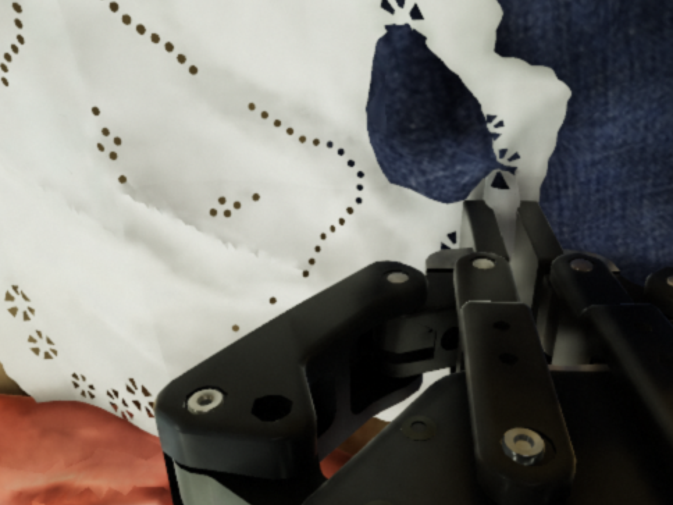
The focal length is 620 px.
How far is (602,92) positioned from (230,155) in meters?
0.10

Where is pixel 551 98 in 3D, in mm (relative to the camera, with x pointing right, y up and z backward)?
(51, 37, -145)

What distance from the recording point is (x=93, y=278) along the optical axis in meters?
0.19

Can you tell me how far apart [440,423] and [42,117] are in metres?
0.13

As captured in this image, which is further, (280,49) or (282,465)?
(280,49)

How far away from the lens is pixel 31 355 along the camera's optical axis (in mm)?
239

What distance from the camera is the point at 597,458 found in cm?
8.1

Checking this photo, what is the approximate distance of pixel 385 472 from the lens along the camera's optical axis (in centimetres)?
8.0

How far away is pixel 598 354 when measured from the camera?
0.335 feet

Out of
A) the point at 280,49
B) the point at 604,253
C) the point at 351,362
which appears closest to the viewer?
the point at 351,362

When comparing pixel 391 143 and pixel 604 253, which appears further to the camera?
pixel 604 253

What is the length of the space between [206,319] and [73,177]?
0.185 feet

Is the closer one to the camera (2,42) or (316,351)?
(316,351)

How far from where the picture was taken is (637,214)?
171 mm

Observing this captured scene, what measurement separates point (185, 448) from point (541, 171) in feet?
0.39

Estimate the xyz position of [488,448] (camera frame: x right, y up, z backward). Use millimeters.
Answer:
(19, -24, -74)

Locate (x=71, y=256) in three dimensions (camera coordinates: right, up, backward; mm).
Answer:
(-77, -1, -191)

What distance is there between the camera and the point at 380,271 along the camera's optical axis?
0.409 feet

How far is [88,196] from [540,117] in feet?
0.40

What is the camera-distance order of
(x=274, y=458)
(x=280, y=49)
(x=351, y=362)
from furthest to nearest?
(x=280, y=49) > (x=351, y=362) > (x=274, y=458)

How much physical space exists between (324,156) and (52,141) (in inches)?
2.78

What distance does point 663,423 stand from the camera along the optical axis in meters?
0.08

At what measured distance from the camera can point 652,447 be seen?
0.08 meters
